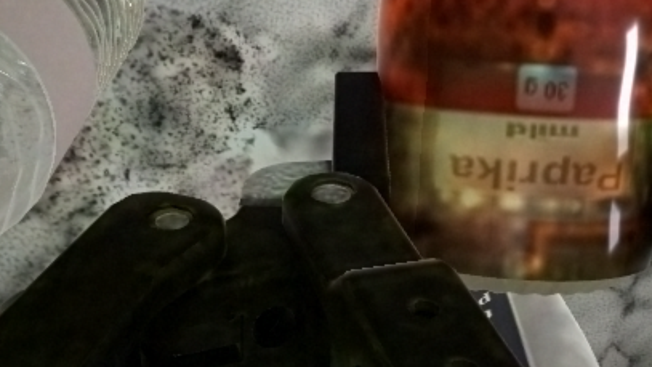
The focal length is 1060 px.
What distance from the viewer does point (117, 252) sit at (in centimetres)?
11.2

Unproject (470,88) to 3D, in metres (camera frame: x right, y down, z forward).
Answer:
(0.020, -0.013, 0.145)

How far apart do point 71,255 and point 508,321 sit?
27.3 cm

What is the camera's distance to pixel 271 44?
0.389 m

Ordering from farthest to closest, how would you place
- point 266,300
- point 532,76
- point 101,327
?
point 532,76
point 266,300
point 101,327

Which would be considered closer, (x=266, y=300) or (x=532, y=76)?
(x=266, y=300)

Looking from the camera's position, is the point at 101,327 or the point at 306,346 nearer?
the point at 101,327

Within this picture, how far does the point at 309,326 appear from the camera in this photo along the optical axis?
12.5 centimetres

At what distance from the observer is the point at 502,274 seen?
14.7 centimetres

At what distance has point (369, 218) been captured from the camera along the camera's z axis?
11.9cm

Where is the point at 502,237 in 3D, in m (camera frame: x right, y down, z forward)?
(0.024, 0.007, 0.146)

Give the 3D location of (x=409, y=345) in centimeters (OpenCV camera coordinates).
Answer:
(0.7, 1.4, 9.2)

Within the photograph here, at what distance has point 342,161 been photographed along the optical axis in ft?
0.452

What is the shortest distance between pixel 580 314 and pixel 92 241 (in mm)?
349

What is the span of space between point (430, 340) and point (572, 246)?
0.059 metres

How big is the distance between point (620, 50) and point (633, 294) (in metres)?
0.306

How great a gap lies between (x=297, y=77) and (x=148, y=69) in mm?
55

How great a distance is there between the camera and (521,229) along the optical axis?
146 millimetres

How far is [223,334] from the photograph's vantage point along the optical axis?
0.122m

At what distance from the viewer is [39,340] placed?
0.099 meters

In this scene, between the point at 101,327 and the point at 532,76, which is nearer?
the point at 101,327

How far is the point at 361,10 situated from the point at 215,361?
273 millimetres

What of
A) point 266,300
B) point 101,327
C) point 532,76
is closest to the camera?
point 101,327
